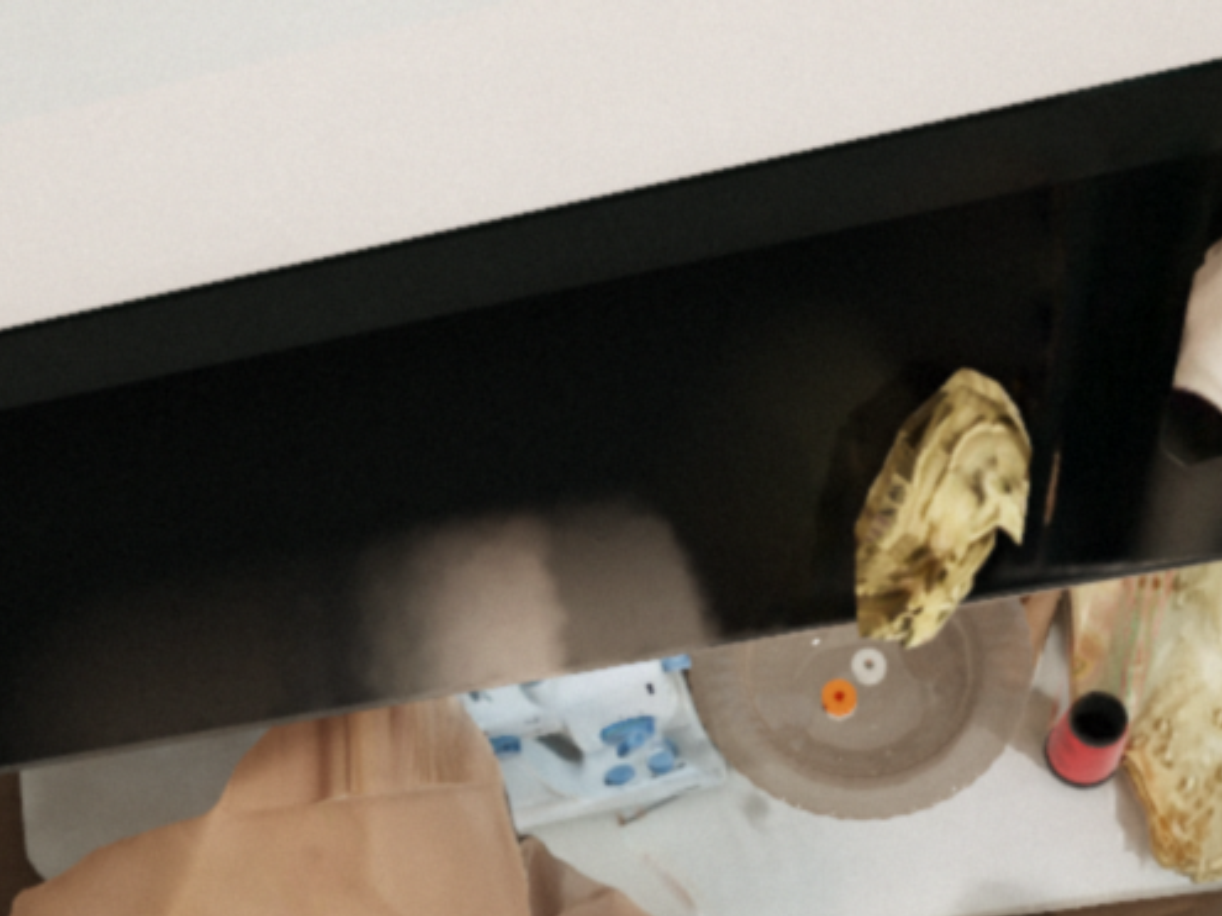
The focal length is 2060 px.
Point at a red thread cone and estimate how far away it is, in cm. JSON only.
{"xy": [1077, 732], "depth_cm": 118.5}
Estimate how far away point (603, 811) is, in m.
1.364
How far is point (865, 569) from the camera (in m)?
1.073
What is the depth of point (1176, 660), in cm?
126.5
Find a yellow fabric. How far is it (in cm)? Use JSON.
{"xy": [917, 551], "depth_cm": 107.2}
